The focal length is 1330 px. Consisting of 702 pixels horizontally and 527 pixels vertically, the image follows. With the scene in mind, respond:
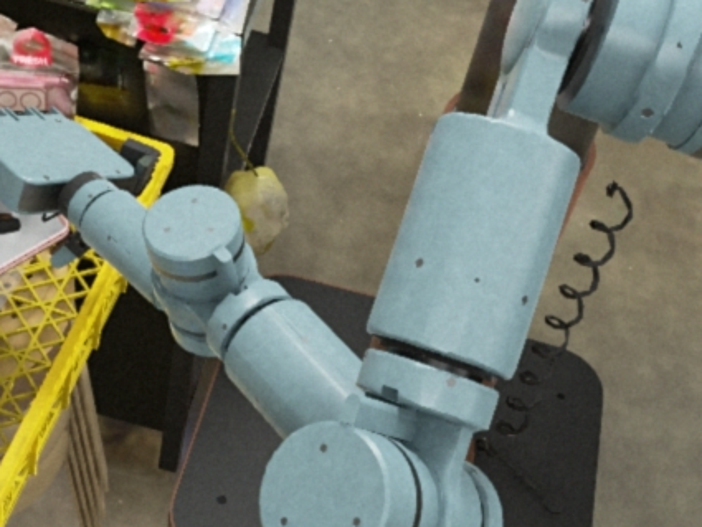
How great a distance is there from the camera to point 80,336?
1.125 meters

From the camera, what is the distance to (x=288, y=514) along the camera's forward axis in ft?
2.135

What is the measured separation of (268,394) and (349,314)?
1.090 metres

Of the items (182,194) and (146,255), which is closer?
(182,194)

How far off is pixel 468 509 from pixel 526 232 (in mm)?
148

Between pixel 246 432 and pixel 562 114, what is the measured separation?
0.712 metres

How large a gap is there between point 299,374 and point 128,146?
0.339 m

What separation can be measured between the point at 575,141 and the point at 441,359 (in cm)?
60.8

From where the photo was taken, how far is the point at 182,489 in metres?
1.659

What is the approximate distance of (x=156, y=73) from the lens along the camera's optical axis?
131.0 cm

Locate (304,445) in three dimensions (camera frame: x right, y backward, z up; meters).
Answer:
(-0.023, -0.656, -0.089)

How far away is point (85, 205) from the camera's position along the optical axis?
95.8 centimetres

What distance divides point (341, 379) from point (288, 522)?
5.52 inches

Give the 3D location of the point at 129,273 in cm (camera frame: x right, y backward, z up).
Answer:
(-15.5, -92.7, -0.7)

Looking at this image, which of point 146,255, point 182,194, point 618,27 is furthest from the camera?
point 146,255

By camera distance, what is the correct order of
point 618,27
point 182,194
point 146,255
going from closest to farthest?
point 618,27
point 182,194
point 146,255

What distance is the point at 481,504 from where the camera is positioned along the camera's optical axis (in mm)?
727

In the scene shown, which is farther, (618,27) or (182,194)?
(182,194)

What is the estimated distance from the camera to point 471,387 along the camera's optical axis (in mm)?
675

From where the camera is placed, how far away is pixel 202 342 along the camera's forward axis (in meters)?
0.884

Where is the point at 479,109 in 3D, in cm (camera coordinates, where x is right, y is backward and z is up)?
(12.0, -123.9, 14.3)

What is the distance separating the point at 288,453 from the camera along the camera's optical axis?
66.0 cm
